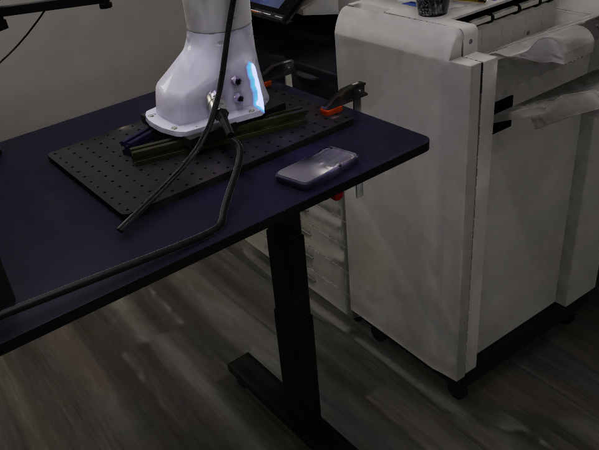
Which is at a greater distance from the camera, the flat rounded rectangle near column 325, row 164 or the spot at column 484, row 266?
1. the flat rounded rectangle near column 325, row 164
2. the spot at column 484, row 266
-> 2
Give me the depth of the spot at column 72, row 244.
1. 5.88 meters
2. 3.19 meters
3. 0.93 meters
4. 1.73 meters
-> 3
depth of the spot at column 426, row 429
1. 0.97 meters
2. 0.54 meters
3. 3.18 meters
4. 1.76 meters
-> 4
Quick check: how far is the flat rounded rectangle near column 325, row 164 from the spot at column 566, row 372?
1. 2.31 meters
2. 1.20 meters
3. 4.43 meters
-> 2
